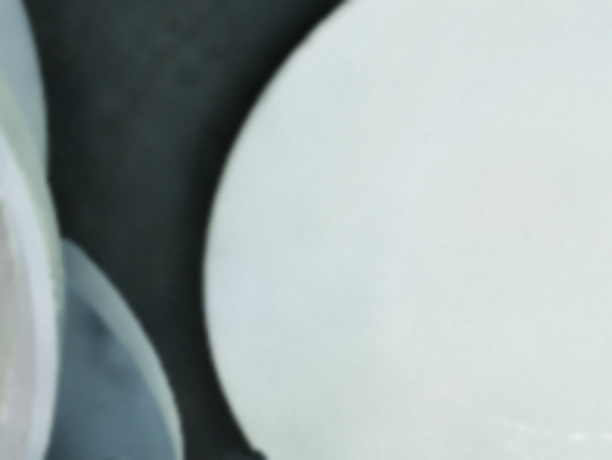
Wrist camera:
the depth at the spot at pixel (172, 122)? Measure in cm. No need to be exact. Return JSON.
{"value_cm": 24}
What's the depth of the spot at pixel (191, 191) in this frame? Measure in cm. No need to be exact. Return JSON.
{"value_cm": 24}
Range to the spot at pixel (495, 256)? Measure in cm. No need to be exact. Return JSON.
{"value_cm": 24}
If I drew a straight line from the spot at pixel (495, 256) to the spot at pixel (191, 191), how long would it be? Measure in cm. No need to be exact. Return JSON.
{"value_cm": 4}
